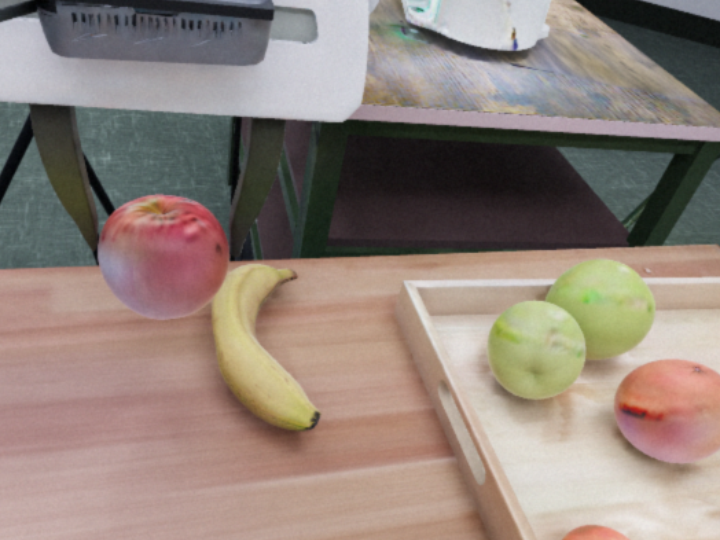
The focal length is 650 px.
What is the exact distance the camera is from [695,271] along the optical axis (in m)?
0.720

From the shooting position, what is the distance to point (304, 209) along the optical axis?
0.736m

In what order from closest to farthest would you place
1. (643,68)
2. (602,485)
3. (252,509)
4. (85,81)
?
(85,81)
(252,509)
(602,485)
(643,68)

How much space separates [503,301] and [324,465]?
0.236 metres

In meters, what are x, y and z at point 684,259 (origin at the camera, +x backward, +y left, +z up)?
(-0.737, -0.347, 0.008)

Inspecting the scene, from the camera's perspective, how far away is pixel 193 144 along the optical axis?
1729mm

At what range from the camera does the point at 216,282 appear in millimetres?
382

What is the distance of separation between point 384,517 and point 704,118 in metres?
0.634

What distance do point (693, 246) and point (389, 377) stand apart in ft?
1.460

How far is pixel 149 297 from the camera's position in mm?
364

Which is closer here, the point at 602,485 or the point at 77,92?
the point at 77,92

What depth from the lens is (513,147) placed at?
1.062 meters

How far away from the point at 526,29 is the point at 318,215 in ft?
1.091

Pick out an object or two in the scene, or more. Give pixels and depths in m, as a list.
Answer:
- large reddish-orange fruit (698, 399): 0.442 m
- red apple (161, 261): 0.355 m
- banana (276, 396): 0.423 m

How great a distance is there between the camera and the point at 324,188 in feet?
2.344

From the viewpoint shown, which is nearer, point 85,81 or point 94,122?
point 85,81

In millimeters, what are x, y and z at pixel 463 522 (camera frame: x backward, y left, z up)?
(-411, -65, -164)

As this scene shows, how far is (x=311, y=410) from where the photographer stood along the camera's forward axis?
0.420m
